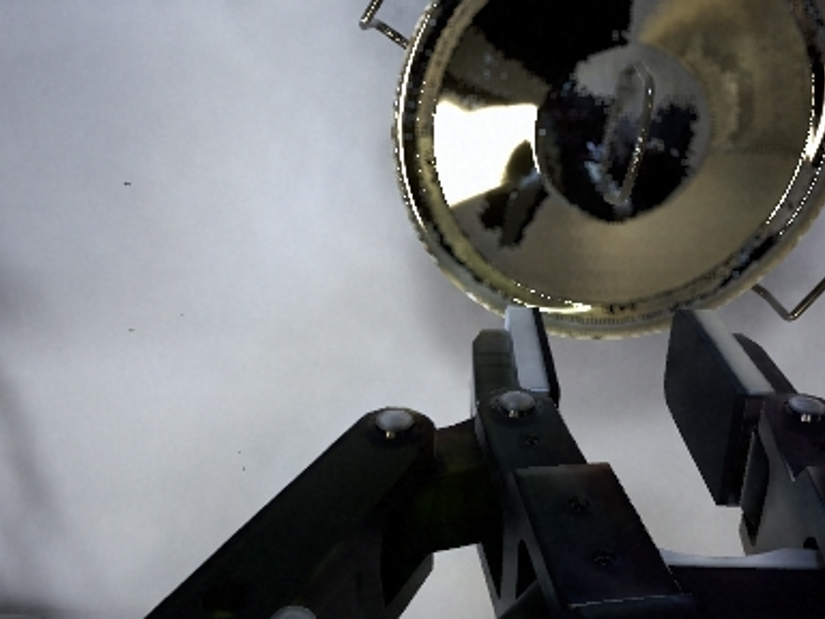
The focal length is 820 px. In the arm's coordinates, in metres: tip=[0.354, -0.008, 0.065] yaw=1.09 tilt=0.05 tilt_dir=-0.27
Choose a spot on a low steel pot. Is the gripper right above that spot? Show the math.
Low steel pot: at (757, 286)
Where the gripper would land: (576, 285)
Error right in the picture ~ 0.046 m
Error up in the picture ~ -0.004 m
Picture right, in the arm's axes = (cos(yaw), sin(yaw)) = (cos(1.09), sin(1.09)) = (0.462, 0.887)
Picture up, in the arm's axes = (-sin(yaw), cos(yaw)) = (-0.887, 0.462)
Move = error right * picture right + error up * picture up = 0.046 * (0.462, 0.887) + (-0.004) * (-0.887, 0.462) = (0.025, 0.039) m
Target = tip + move = (0.354, -0.008) + (0.025, 0.039) = (0.379, 0.031) m
Distance to move = sqrt(0.025**2 + 0.039**2) = 0.046 m
Lined up (within 0.02 m)? 0.046 >= 0.02, so no
